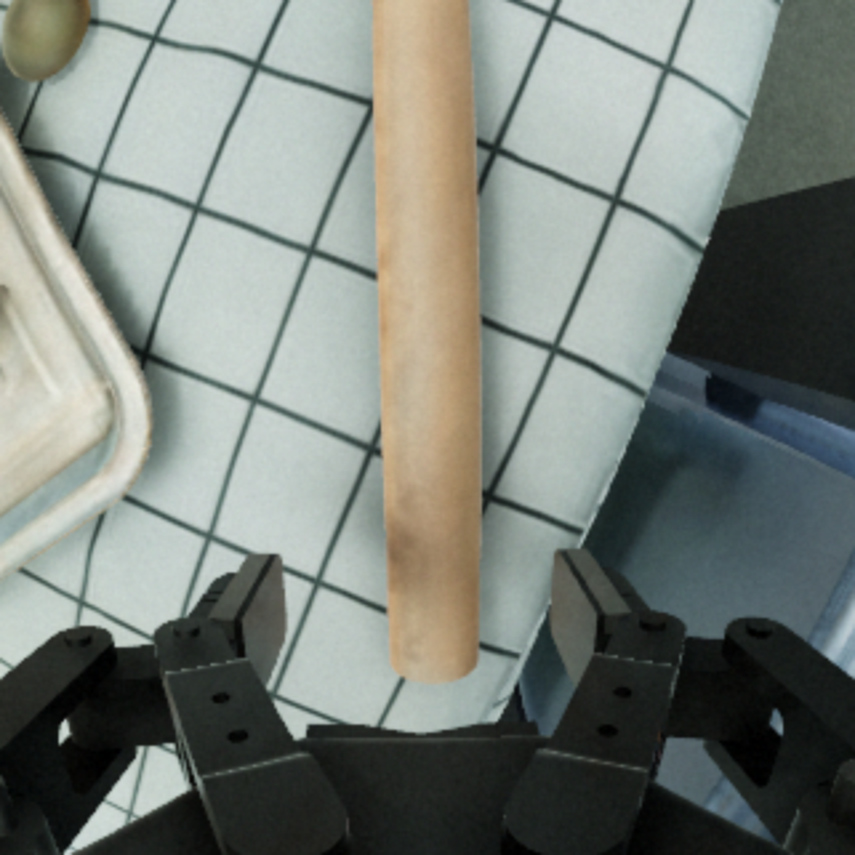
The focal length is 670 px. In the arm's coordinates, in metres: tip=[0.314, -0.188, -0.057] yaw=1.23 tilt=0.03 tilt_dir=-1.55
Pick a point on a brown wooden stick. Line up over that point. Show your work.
Brown wooden stick: at (432, 259)
Going straight down, the gripper lands at: (420, 548)
Gap right in the picture ≈ 0.005 m
Gap up in the picture ≈ 0.076 m
Picture right, in the arm's axes = (cos(yaw), sin(yaw)) = (cos(1.23), sin(1.23)) = (0.334, 0.942)
Picture up, in the arm's axes = (-sin(yaw), cos(yaw)) = (-0.942, 0.334)
Move = gap right × picture right + gap up × picture up = 0.005 × (0.334, 0.942) + 0.076 × (-0.942, 0.334) = (-0.070, 0.030) m
Target = tip + move = (0.314, -0.188) + (-0.070, 0.030) = (0.244, -0.158) m
Distance to move = √((-0.070)² + 0.030²) = 0.076 m
Already lined up (within 0.02 m)? 0.076 ≥ 0.02, so no
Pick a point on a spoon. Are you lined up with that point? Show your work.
Spoon: at (59, 27)
Going straight down, the gripper lands at: (420, 548)
Gap right in the picture ≈ -0.110 m
Gap up in the picture ≈ 0.160 m
Picture right, in the arm's axes = (cos(yaw), sin(yaw)) = (cos(1.23), sin(1.23)) = (0.334, 0.942)
Picture up, in the arm's axes = (-sin(yaw), cos(yaw)) = (-0.942, 0.334)
Move = gap right × picture right + gap up × picture up = -0.110 × (0.334, 0.942) + 0.160 × (-0.942, 0.334) = (-0.187, -0.050) m
Target = tip + move = (0.314, -0.188) + (-0.187, -0.050) = (0.127, -0.238) m
Distance to move = √((-0.187)² + (-0.050)²) = 0.194 m
Lined up (within 0.02 m)? 0.194 ≥ 0.02, so no
